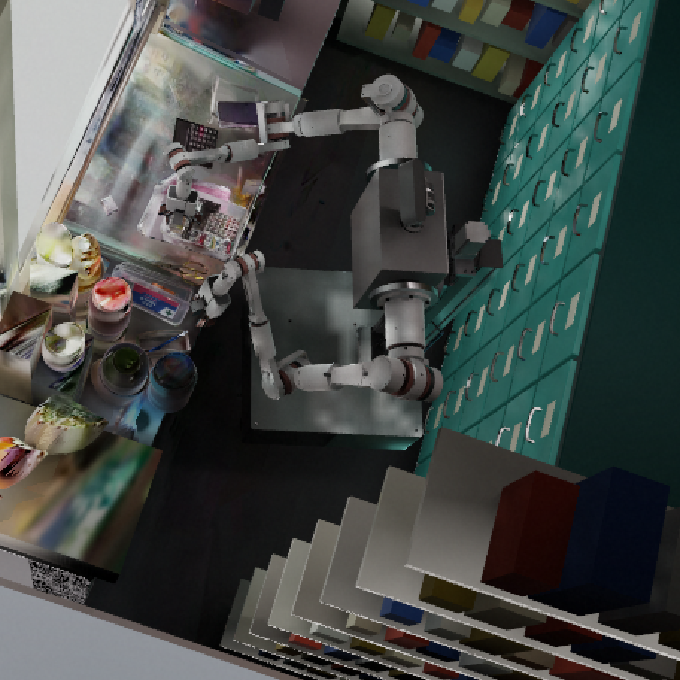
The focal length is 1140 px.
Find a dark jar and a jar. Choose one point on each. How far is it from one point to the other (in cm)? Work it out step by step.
Dark jar: at (133, 367), depth: about 297.1 cm
Jar: at (60, 343), depth: about 279.9 cm
Offset across the image: about 17.5 cm
Depth offset = 297.1 - 279.9 = 17.2 cm
Distance = sqrt(offset across the image^2 + depth offset^2) = sqrt(17.5^2 + 17.2^2) = 24.5 cm
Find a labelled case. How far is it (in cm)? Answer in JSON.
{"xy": [173, 304], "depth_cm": 328.0}
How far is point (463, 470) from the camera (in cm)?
173.0
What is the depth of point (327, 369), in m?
2.81
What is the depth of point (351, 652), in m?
2.77
